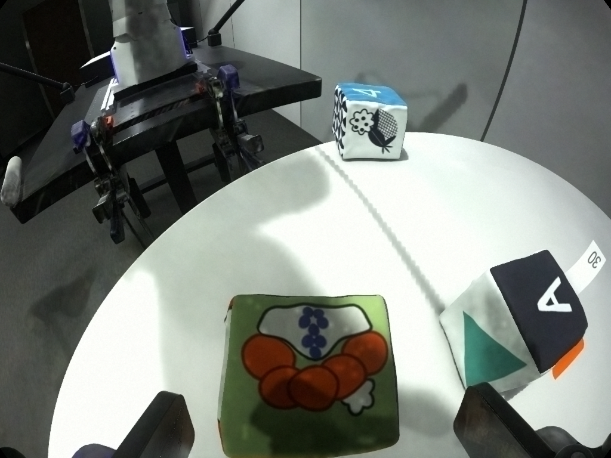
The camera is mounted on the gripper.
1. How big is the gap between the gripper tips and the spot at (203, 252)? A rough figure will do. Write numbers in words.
eight inches
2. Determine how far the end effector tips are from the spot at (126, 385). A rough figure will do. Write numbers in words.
seven inches
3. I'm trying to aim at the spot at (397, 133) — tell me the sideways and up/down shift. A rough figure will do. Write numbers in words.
right by four inches, then up by six inches
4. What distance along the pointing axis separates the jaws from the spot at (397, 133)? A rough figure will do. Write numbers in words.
nine inches
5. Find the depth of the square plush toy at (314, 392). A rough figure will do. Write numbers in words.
four inches
